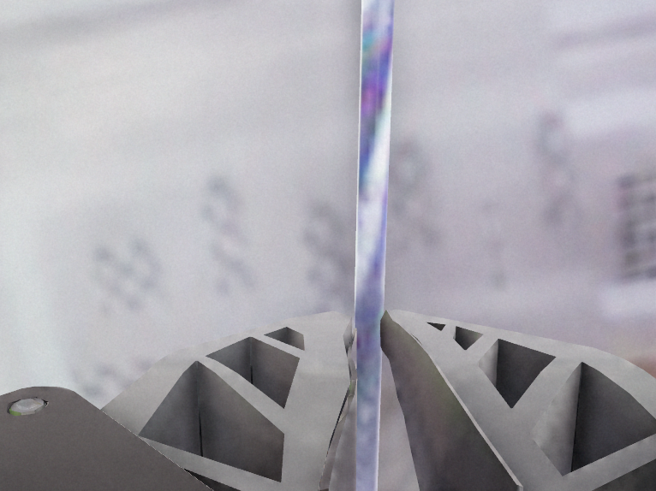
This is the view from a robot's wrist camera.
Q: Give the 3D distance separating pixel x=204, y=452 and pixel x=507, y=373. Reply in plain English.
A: Around 1.5in, point to point.
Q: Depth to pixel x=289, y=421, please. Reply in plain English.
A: About 2.6in.
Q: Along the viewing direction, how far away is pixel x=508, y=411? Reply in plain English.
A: Approximately 2.6in.
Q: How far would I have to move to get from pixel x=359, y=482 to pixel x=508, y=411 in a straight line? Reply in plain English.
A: ~2.4in
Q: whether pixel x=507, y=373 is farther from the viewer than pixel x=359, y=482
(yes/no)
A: No
